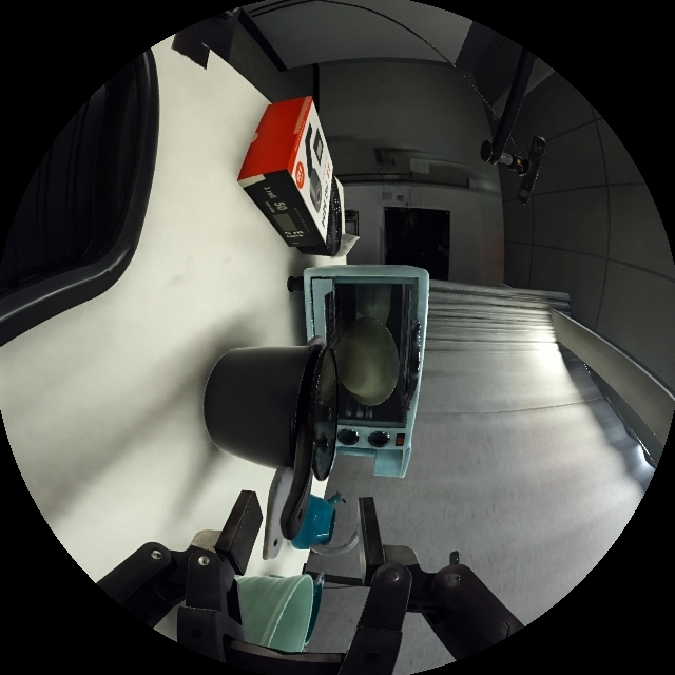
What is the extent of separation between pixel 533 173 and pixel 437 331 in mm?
1396

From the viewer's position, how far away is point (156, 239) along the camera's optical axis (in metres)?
0.11

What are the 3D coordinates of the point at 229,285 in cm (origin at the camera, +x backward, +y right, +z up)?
(-20.1, -10.0, 4.8)

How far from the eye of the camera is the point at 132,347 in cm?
10.1

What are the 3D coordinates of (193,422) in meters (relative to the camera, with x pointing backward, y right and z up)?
(-0.153, -0.111, -0.066)

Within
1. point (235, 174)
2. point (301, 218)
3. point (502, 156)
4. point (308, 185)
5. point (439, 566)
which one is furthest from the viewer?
point (439, 566)

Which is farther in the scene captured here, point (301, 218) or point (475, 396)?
point (475, 396)

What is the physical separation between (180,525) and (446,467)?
1.10 m

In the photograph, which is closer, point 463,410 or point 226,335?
point 226,335

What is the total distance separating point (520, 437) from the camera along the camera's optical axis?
0.94 m

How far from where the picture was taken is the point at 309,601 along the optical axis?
0.15 meters

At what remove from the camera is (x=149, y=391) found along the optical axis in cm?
11.3

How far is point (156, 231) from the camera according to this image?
0.361 feet

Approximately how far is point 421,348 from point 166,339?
0.31 m

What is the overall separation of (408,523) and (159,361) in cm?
95.6

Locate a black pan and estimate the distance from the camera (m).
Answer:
(325, 382), 0.214 m

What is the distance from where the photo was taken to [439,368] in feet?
4.75

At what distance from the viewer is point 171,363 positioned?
134 millimetres
